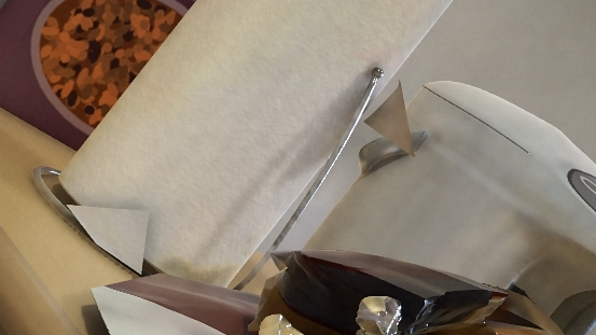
1. Is the snack bag at x=406, y=304 in front of the paper towel holder at x=376, y=72, as seen from the camera? Write 1 for yes and 0 for no.
1
2. How much distance separates the camera from the point at x=287, y=68? (Unit: centimetres) Digits only.
91.9
3. Let me know the depth of the point at x=305, y=163. (Unit: centimetres) Digits only.
95.2
4. How distant is the point at x=33, y=109 from the snack bag at x=406, y=304? (Unit: centimetres) Digits only.
55.6
5. How far is the point at x=226, y=25 from me, looking through this camera? (Unit: centimetres) Digits only.
93.0
6. Given the point at x=149, y=162 and the point at x=33, y=109, return the one farther from the camera.
point at x=33, y=109
